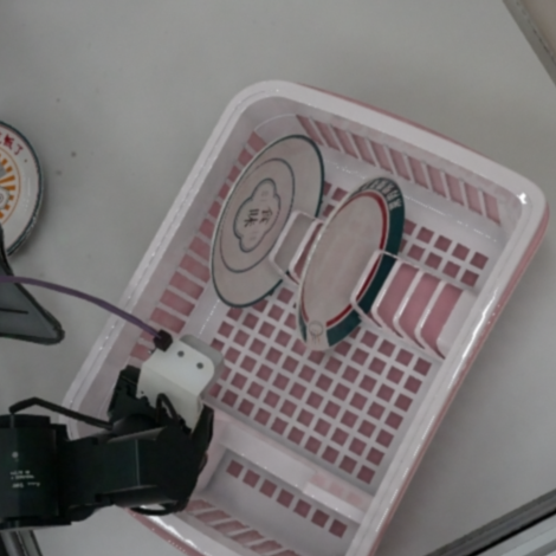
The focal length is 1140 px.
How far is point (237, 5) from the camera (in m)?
1.268
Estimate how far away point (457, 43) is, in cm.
119.3
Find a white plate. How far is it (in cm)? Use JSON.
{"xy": [240, 273], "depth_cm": 111.1}
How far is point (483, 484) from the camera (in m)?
1.088
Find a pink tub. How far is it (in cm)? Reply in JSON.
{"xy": [540, 238], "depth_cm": 97.9}
